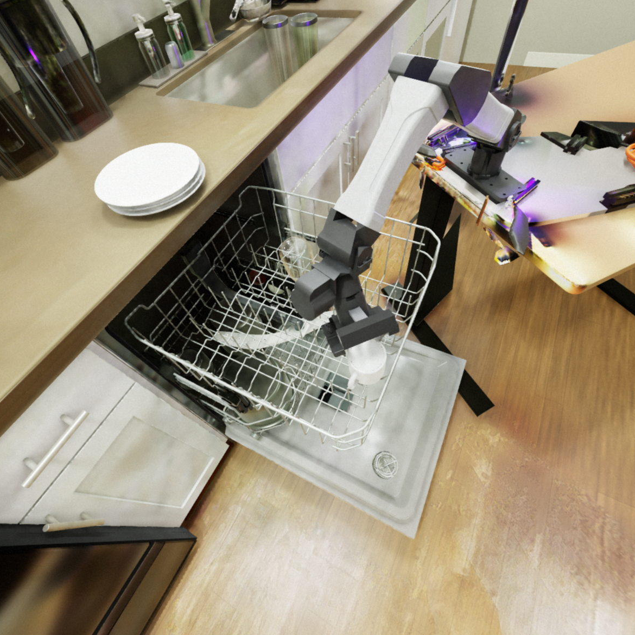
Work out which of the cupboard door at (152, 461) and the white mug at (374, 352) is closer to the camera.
the white mug

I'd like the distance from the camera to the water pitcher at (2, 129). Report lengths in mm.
about 692 mm

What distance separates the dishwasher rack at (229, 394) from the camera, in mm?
about 604 mm

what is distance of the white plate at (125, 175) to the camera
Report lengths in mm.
about 652 mm

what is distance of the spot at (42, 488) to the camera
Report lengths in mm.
about 546 mm

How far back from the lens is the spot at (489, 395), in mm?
about 1275 mm

